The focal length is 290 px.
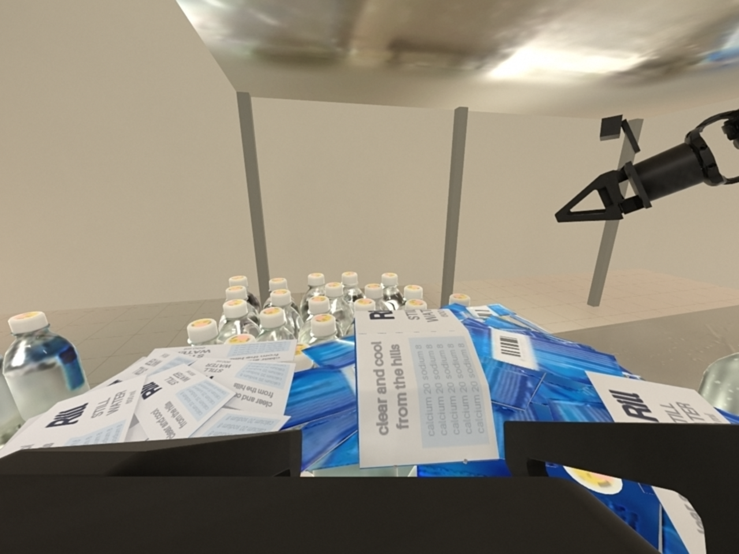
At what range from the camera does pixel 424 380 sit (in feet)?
0.388

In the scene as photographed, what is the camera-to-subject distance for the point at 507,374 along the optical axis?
0.193 meters

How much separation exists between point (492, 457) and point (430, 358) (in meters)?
0.043

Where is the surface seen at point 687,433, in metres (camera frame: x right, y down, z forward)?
(0.050, 0.025, 0.045)

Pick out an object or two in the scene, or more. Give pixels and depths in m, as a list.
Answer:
- blue label (526, 354): 0.206 m

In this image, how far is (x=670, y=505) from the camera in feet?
0.349

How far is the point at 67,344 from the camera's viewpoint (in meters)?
0.355

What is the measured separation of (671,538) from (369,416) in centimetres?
11.8

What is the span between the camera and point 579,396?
0.175m

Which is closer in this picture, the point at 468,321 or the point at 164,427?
the point at 164,427

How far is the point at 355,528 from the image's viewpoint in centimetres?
2.5

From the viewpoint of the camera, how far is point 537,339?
0.229 metres

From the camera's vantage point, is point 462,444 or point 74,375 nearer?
point 462,444

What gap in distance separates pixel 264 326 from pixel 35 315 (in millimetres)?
266

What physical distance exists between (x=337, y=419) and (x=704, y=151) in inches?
20.07

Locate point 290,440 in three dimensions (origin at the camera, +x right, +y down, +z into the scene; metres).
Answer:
(-0.024, 0.049, 0.085)

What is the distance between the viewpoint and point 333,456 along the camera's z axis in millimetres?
153

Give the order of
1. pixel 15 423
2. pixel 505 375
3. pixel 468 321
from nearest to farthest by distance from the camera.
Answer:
pixel 505 375 < pixel 468 321 < pixel 15 423
